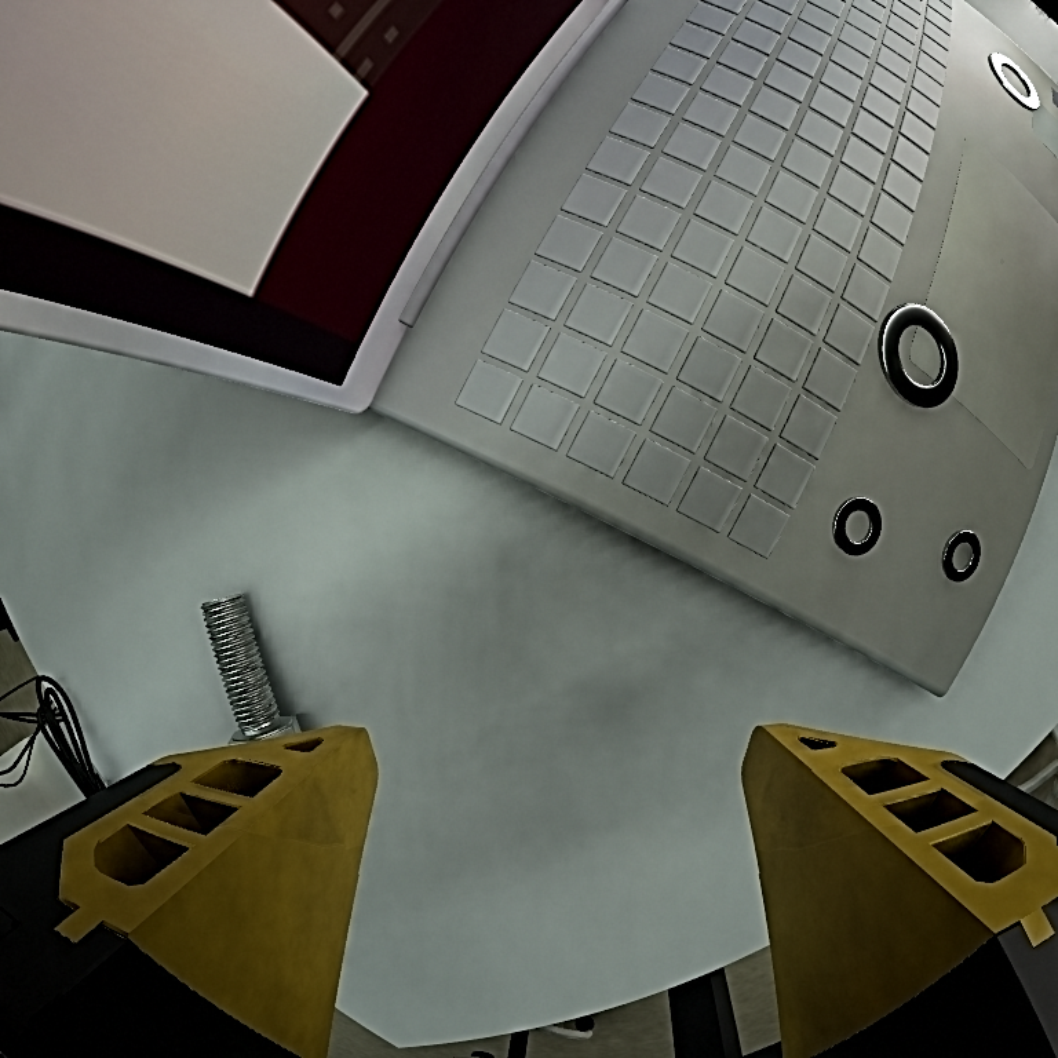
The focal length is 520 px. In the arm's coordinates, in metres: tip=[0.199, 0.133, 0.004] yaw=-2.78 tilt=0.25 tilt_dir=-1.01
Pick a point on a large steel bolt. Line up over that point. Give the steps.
Large steel bolt: pixel (240, 649)
Spot straight below the gripper: (571, 611)
Offset right in the picture ≈ -0.126 m
Offset up in the picture ≈ -0.016 m
Picture right, in the arm's axes = (cos(yaw), sin(yaw)) = (cos(-2.78), sin(-2.78)) = (-0.935, -0.354)
Picture up, in the arm's axes = (-sin(yaw), cos(yaw)) = (0.354, -0.935)
Move = offset right * picture right + offset up * picture up = -0.126 * (-0.935, -0.354) + (-0.016) * (0.354, -0.935) = (0.112, 0.060) m
Target = tip + move = (0.199, 0.133) + (0.112, 0.060) = (0.311, 0.193) m
Distance to move = sqrt(0.112^2 + 0.060^2) = 0.127 m
Lined up before moving (within 0.02 m)? 0.127 >= 0.02, so no
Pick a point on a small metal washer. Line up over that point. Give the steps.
Small metal washer: pixel (876, 518)
Spot straight below the gripper: (571, 611)
Offset right in the picture ≈ 0.104 m
Offset up in the picture ≈ 0.034 m
Picture right, in the arm's axes = (cos(yaw), sin(yaw)) = (cos(-2.78), sin(-2.78)) = (-0.935, -0.354)
Picture up, in the arm's axes = (-sin(yaw), cos(yaw)) = (0.354, -0.935)
Move = offset right * picture right + offset up * picture up = 0.104 * (-0.935, -0.354) + 0.034 * (0.354, -0.935) = (-0.085, -0.069) m
Target = tip + move = (0.199, 0.133) + (-0.085, -0.069) = (0.114, 0.064) m
Distance to move = sqrt((-0.085)^2 + (-0.069)^2) = 0.109 m
Lined up before moving (within 0.02 m)? 0.109 >= 0.02, so no
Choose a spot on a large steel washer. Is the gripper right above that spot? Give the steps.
Large steel washer: pixel (948, 365)
Spot straight below the gripper: (571, 611)
Offset right in the picture ≈ 0.136 m
Offset up in the picture ≈ 0.088 m
Picture right, in the arm's axes = (cos(yaw), sin(yaw)) = (cos(-2.78), sin(-2.78)) = (-0.935, -0.354)
Picture up, in the arm's axes = (-sin(yaw), cos(yaw)) = (0.354, -0.935)
Move = offset right * picture right + offset up * picture up = 0.136 * (-0.935, -0.354) + 0.088 * (0.354, -0.935) = (-0.096, -0.130) m
Target = tip + move = (0.199, 0.133) + (-0.096, -0.130) = (0.103, 0.003) m
Distance to move = sqrt((-0.096)^2 + (-0.130)^2) = 0.162 m
Lined up (within 0.02 m)? 0.162 >= 0.02, so no
